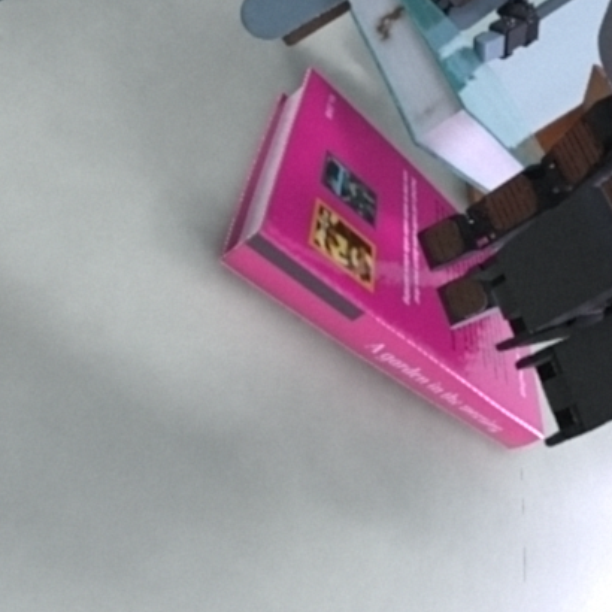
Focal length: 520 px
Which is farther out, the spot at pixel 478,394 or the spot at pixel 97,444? The spot at pixel 478,394, it's more distant.
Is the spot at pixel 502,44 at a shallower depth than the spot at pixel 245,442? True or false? False.
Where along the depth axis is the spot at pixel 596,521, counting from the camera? The camera is 39.8 centimetres from the spot at pixel 596,521.
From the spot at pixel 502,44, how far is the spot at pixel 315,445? Straight line: 35.4 centimetres.
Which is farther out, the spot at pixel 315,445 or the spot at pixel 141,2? the spot at pixel 141,2
